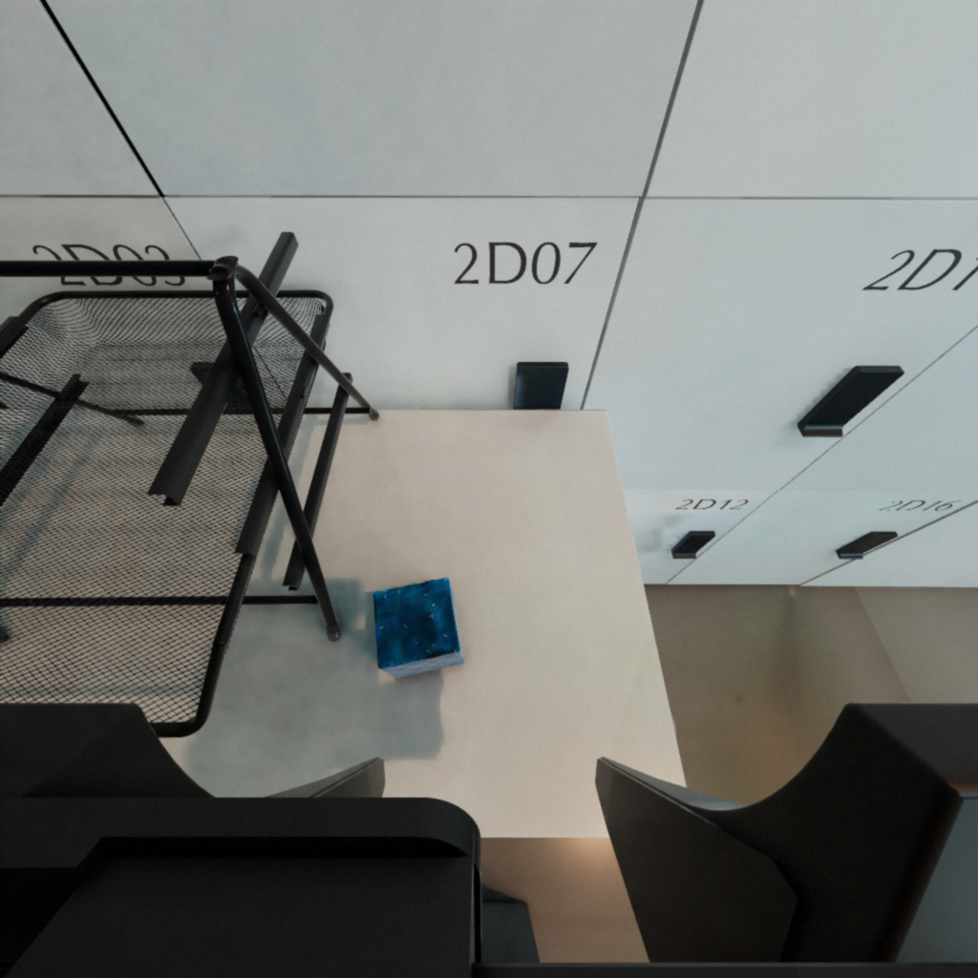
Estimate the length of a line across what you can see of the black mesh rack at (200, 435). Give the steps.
Physical span: about 25.1 cm
Edges: (189, 260), (189, 735)
Apparent span = 735 - 260 = 475 px
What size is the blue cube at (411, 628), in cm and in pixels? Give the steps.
Physical span: about 6.0 cm
Edges: (375, 634), (457, 621)
Apparent span = sqrt((457 - 375)^2 + (634 - 621)^2) = 83 px
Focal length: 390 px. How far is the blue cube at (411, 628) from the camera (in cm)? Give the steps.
Depth = focal length * physical span / apparent span = 390 * 6.0 / 83 = 28.2 cm
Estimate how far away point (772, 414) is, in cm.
51.7
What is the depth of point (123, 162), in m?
0.291
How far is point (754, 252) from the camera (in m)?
0.342
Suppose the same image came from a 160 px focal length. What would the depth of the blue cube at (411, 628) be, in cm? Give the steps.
Depth = focal length * physical span / apparent span = 160 * 6.0 / 83 = 11.6 cm
